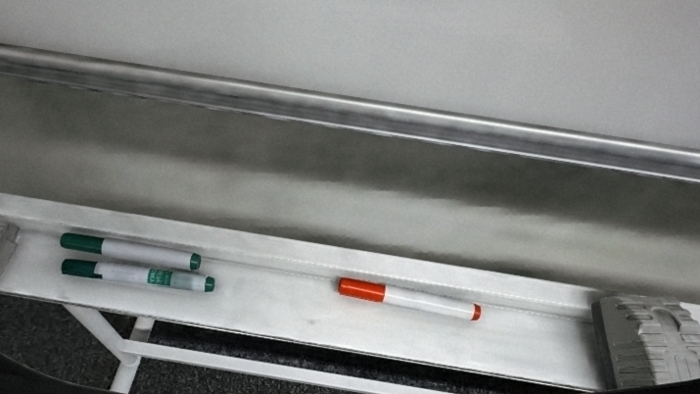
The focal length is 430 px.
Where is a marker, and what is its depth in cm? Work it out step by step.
Location: (205, 281)
Edges: (93, 269), (214, 284)
Size in pixels = sqrt((214 - 93)^2 + (284 - 269)^2) = 122 px
Real size ≈ 11.4 cm
Distance from the camera = focal length * real size / size in pixels = 430 * 11.4 / 122 = 40.2 cm
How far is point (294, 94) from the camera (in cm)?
22.6
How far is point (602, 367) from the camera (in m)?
0.388
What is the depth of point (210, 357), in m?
0.834
